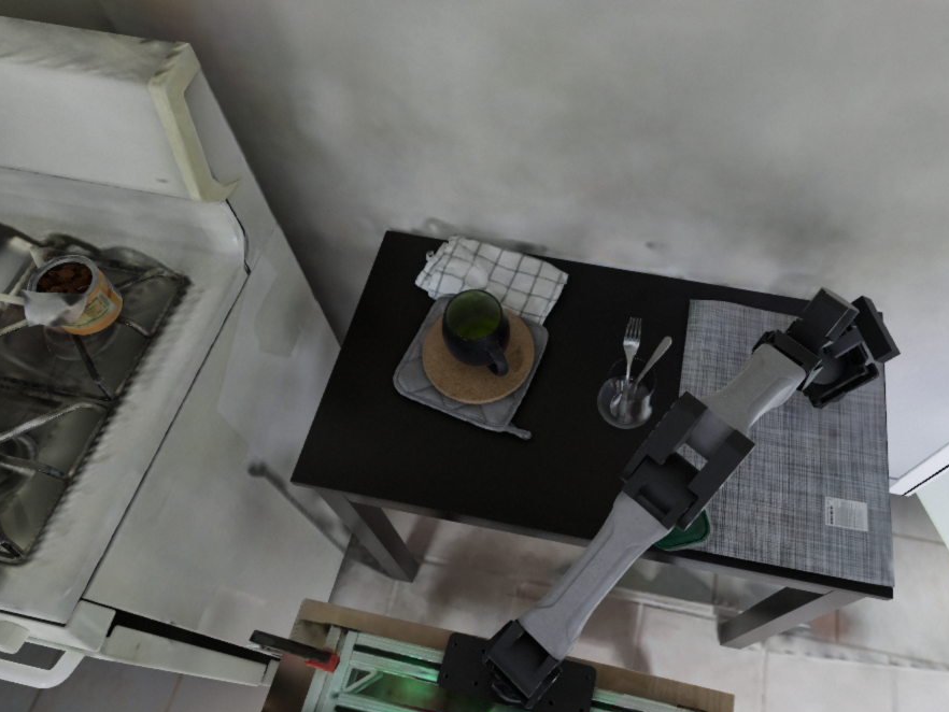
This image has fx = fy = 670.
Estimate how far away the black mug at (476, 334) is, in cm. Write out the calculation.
Real size ≈ 11.7 cm
Edge pixels: (476, 289), (476, 366)
Size in pixels = 366 − 289 = 77 px
Distance = focal length × real size / size in pixels = 670 × 11.7 / 77 = 101.8 cm
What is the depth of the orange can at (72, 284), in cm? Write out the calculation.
Real size ≈ 10.2 cm
Edge pixels: (72, 255), (72, 334)
Size in pixels = 334 − 255 = 79 px
Distance = focal length × real size / size in pixels = 670 × 10.2 / 79 = 86.5 cm
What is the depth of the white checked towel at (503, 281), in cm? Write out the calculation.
Real size ≈ 23.0 cm
Edge pixels: (428, 262), (559, 296)
Size in pixels = √((559 − 428)² + (296 − 262)²) = 135 px
Distance = focal length × real size / size in pixels = 670 × 23.0 / 135 = 114.1 cm
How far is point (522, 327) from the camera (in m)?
1.104
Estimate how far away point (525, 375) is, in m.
1.072
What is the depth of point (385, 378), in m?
1.088
